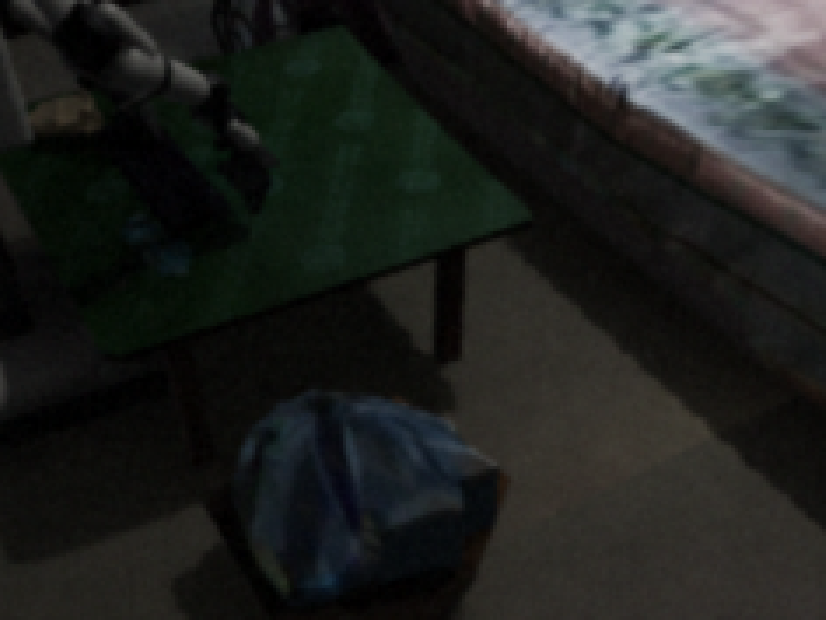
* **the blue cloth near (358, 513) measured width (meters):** 0.4
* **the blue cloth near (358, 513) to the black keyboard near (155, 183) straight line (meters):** 0.8
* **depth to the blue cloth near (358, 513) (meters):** 1.6
